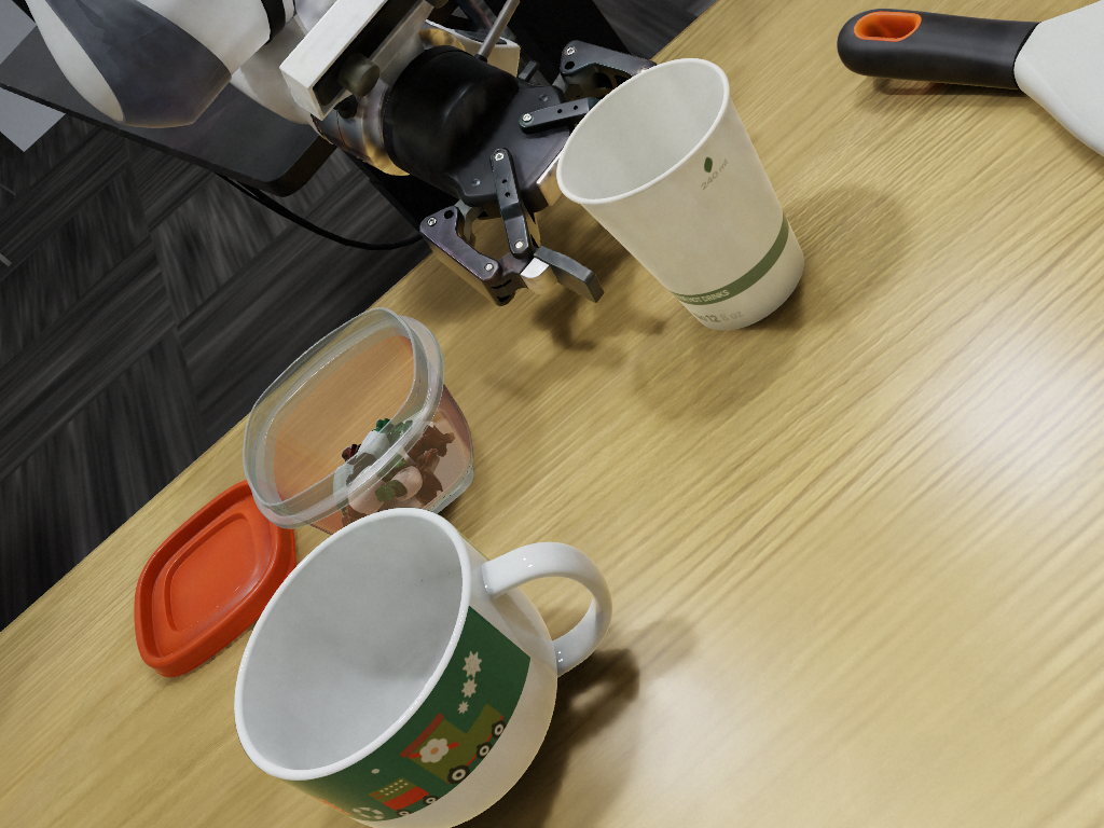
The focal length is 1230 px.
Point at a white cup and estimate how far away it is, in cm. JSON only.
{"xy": [688, 141], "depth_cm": 60.0}
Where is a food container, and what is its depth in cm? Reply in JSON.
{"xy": [436, 430], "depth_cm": 60.7}
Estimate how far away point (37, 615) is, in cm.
82.9
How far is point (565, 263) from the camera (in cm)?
61.8
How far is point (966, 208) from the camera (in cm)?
56.2
